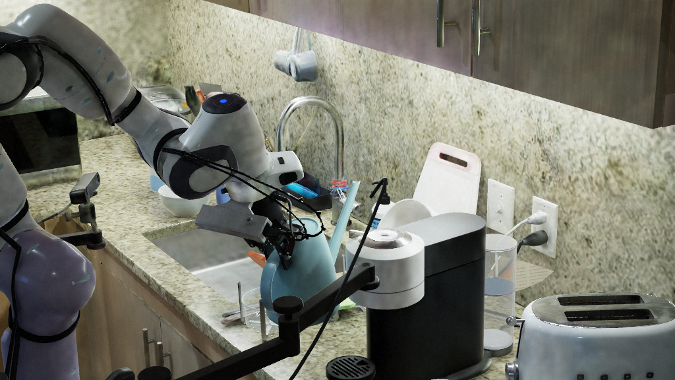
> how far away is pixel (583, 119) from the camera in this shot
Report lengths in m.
approx. 2.04 m
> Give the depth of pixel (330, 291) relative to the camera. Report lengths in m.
approx. 1.48 m
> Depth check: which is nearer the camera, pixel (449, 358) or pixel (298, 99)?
pixel (449, 358)
